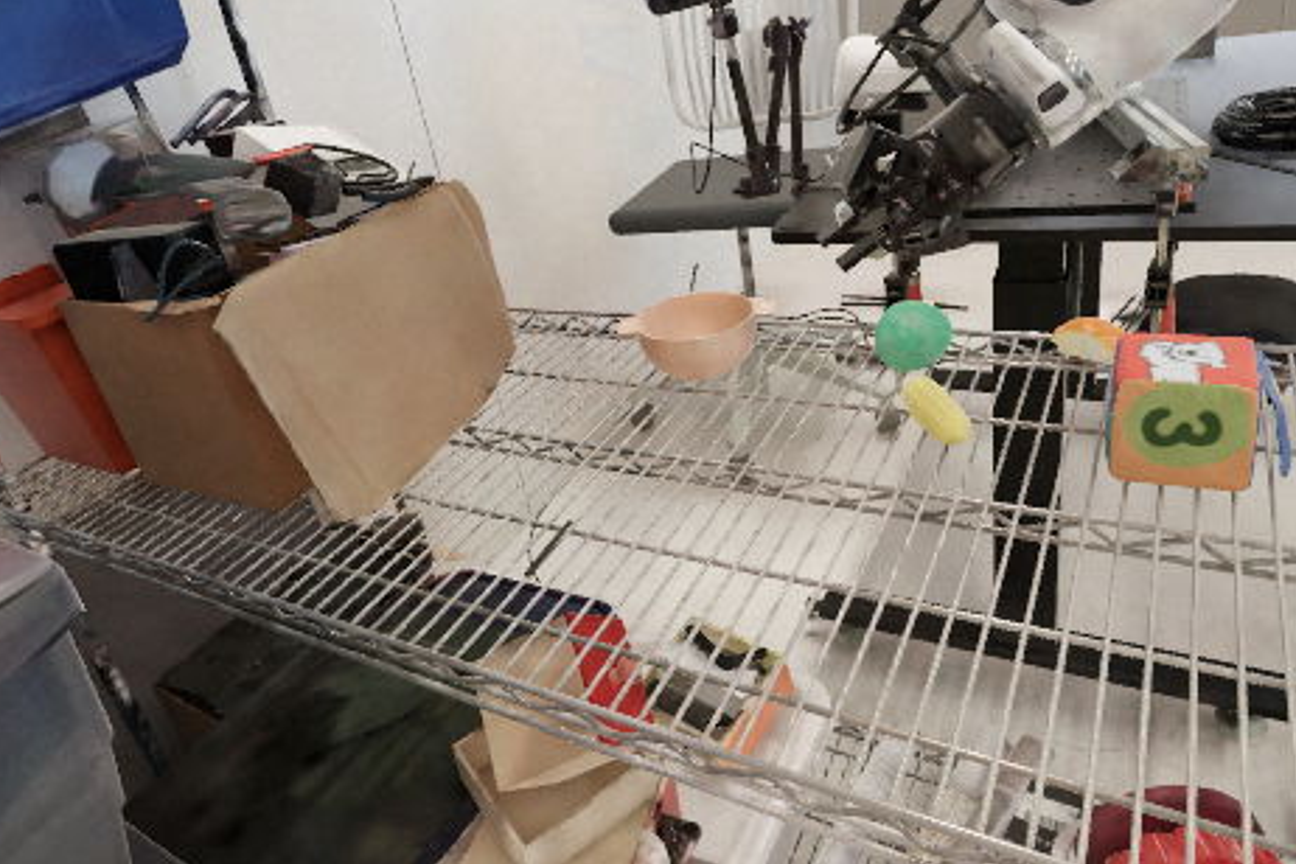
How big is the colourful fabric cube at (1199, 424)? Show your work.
Actual size ≈ 10.2 cm
Edges: (1199, 337), (1199, 488)
Size in pixels = 488 − 337 = 151 px
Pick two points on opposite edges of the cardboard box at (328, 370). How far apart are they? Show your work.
Actual size ≈ 40.7 cm
Edges: (123, 435), (509, 314)
Size in pixels = √((509 − 123)² + (435 − 314)²) = 405 px
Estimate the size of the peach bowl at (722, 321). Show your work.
Actual size ≈ 13.0 cm
Edges: (620, 336), (754, 336)
Size in pixels = 754 − 620 = 134 px
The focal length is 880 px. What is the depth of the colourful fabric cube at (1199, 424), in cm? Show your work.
Distance = focal length × actual size ÷ size in pixels = 880 × 10.2 ÷ 151 = 59.4 cm
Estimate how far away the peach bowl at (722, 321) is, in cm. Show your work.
Distance = focal length × actual size ÷ size in pixels = 880 × 13.0 ÷ 134 = 85.4 cm
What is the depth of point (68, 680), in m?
0.493
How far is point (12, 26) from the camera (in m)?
0.853
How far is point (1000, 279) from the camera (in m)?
1.071
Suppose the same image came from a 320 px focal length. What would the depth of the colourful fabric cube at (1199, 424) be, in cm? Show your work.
Distance = focal length × actual size ÷ size in pixels = 320 × 10.2 ÷ 151 = 21.6 cm
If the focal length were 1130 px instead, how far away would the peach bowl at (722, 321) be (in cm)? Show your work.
Distance = focal length × actual size ÷ size in pixels = 1130 × 13.0 ÷ 134 = 109.6 cm
